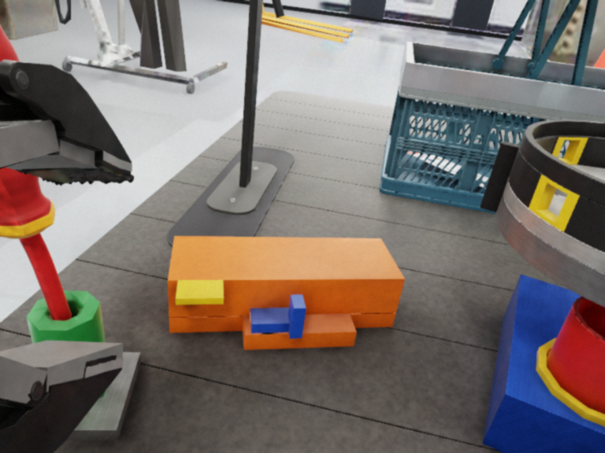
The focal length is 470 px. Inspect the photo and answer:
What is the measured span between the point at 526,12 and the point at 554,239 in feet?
1.624

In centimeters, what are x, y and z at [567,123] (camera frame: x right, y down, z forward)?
(16.6, -6.5, 29.2)

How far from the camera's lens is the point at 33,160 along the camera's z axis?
0.417 ft

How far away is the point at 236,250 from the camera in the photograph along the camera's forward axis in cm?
32.5

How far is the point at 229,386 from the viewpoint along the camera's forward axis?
275mm

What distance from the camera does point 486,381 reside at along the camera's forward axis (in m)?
0.301

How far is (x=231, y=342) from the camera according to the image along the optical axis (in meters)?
0.307

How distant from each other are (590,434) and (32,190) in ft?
0.913

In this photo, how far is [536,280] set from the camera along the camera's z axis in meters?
0.339

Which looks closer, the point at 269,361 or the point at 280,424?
the point at 280,424

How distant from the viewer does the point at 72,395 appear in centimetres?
12.4

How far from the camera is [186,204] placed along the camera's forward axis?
18.45 inches

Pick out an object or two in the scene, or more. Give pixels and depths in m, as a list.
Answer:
- orange block (278, 284): 0.302 m
- teal crate (500, 77): 0.463 m

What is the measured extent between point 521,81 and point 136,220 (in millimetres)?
397

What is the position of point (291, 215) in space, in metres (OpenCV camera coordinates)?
(-0.012, -0.011, 0.473)

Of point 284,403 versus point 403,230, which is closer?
point 284,403

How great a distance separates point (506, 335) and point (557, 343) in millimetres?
55

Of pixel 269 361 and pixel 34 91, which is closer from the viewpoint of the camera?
pixel 34 91
